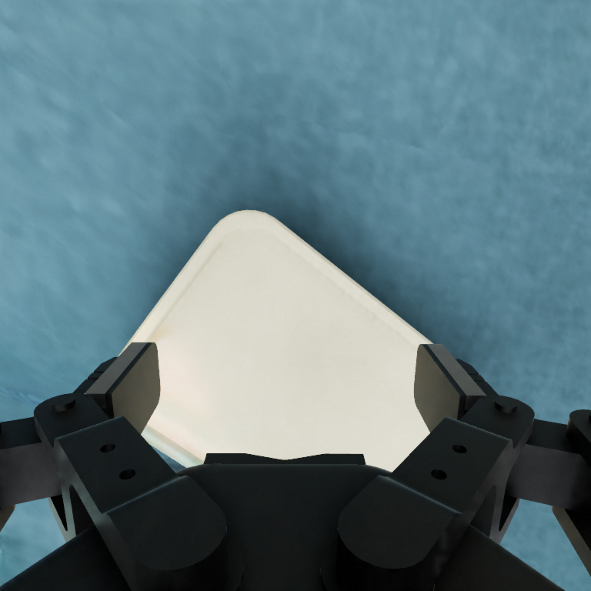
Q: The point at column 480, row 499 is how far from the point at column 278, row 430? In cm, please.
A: 18.3 cm
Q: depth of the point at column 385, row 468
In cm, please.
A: 25.3 cm
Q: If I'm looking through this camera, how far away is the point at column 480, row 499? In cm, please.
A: 7.1 cm
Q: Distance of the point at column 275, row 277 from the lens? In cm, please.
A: 22.1 cm
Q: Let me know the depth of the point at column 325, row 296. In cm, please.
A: 22.5 cm
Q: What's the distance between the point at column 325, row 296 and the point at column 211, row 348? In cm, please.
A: 6.6 cm
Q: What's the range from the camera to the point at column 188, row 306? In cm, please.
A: 22.5 cm
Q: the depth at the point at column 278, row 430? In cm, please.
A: 24.5 cm
